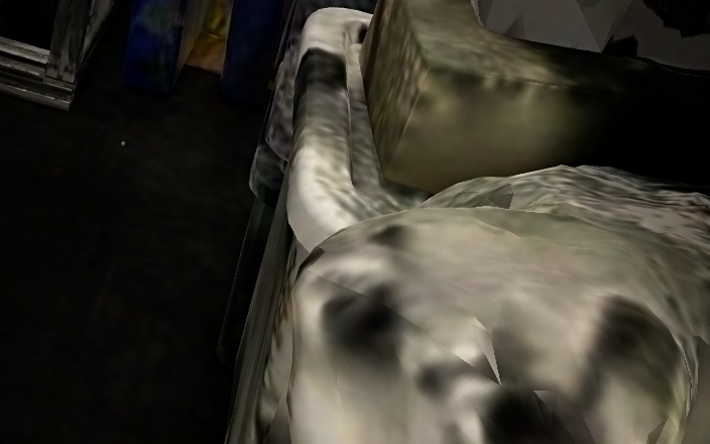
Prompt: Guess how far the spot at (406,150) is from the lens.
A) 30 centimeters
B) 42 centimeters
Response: B

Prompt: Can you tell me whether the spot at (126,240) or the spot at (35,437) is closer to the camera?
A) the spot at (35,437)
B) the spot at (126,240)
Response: A

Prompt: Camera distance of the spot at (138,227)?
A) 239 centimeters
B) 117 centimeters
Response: B

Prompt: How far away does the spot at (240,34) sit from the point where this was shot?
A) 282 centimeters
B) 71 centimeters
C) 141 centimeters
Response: C

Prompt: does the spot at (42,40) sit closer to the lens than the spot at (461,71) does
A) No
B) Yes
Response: A

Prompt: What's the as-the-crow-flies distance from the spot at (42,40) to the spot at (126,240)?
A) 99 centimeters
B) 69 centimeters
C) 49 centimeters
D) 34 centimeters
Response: C

